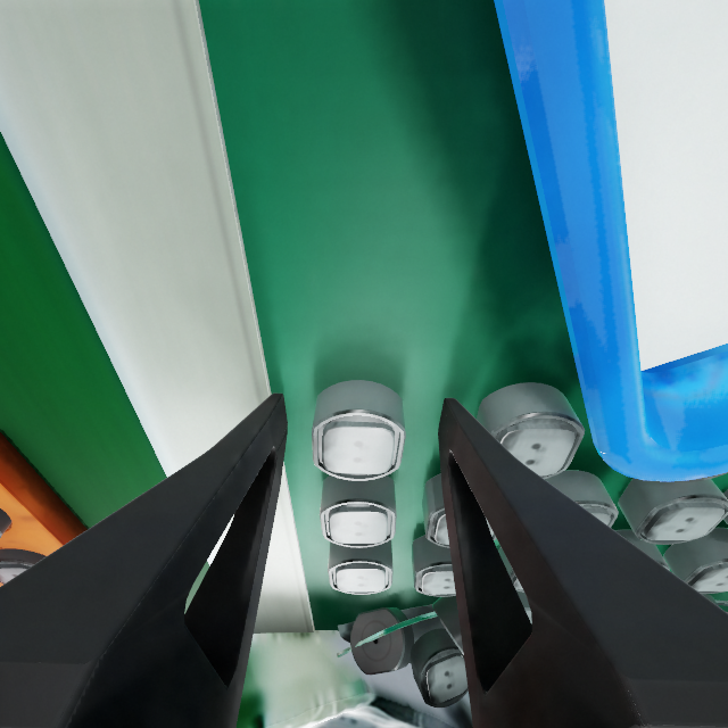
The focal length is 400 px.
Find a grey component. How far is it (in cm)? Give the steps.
Location: (358, 411)
Edge pixels: (311, 430), (404, 430)
Size in the image = 404 - 311 = 93 px
Real size ≈ 2.3 cm
Distance from the camera = focal length * real size / size in the image = 400 * 2.3 / 93 = 9.9 cm
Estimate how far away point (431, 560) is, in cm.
14.5
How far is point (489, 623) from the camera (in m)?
0.085
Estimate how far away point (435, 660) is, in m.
0.173
